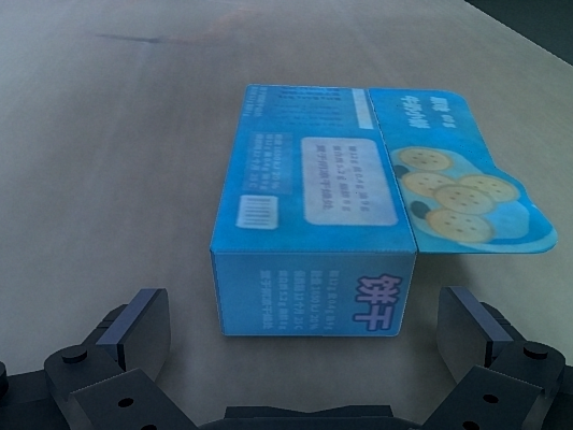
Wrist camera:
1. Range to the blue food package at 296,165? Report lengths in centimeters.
16.9
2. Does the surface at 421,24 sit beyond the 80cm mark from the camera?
no
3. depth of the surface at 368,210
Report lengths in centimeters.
14.7
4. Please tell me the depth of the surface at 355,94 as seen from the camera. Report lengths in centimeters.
21.9
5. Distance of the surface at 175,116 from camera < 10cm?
no
